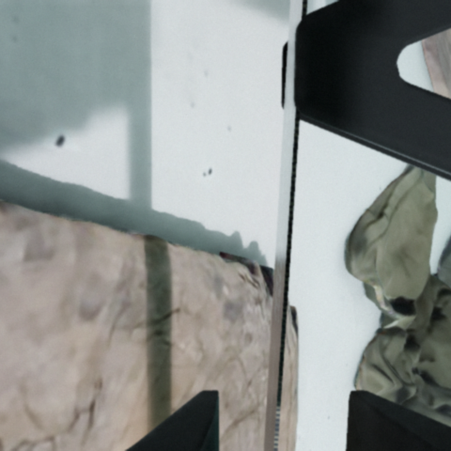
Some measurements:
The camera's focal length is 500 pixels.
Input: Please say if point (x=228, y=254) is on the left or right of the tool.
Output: left
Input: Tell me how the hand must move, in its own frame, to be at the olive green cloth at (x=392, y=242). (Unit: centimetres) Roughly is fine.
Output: 11 centimetres right / 5 centimetres down / 29 centimetres forward
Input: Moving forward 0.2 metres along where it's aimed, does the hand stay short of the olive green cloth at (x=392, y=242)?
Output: yep
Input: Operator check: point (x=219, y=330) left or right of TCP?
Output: left
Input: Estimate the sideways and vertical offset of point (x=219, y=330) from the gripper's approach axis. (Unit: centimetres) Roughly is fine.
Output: 1 centimetre left / 4 centimetres down
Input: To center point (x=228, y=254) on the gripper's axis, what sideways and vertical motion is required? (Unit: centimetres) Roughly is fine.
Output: 1 centimetre left / 2 centimetres down
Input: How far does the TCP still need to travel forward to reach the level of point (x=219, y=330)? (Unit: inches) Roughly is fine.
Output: 5 inches
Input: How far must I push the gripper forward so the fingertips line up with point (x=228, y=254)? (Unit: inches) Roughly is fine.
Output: 6 inches
